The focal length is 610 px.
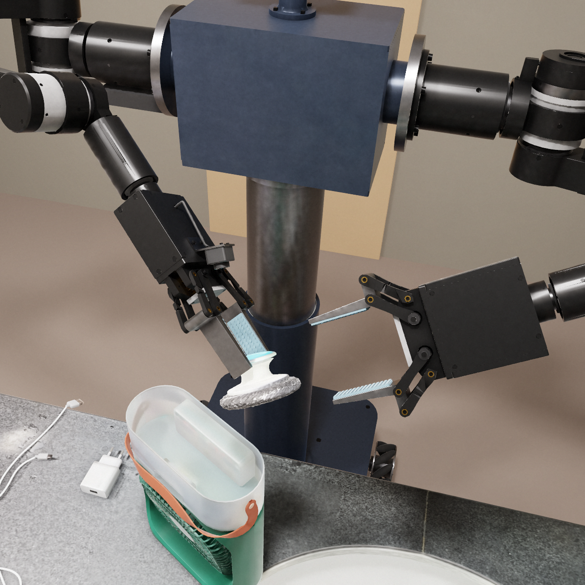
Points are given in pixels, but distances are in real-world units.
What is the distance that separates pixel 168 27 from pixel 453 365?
2.138 feet

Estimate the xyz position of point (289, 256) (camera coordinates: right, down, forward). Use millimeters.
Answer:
(-5, -63, 1079)

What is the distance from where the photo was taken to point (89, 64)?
95.7 centimetres

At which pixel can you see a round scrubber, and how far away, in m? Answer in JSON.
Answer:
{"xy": [268, 390], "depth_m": 0.619}

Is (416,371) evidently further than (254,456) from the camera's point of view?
No

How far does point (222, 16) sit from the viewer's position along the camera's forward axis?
33.62 inches

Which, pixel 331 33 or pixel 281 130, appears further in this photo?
pixel 281 130

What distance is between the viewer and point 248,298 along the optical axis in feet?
2.334

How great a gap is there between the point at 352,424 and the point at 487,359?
47.09 inches

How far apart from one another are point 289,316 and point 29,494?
53.1 cm

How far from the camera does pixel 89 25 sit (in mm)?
960

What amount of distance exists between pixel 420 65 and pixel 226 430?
558 mm

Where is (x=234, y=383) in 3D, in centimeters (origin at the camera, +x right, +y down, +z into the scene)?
(-17.3, 26.9, 181.8)

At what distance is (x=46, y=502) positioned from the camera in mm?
940

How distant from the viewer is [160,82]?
0.909m

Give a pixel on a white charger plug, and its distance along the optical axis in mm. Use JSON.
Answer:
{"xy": [99, 483], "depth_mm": 942}

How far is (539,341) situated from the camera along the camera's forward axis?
54.9 cm

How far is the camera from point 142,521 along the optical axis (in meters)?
0.922

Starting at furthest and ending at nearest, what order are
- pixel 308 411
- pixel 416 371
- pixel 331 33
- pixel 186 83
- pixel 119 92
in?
pixel 308 411 > pixel 119 92 > pixel 186 83 > pixel 331 33 > pixel 416 371
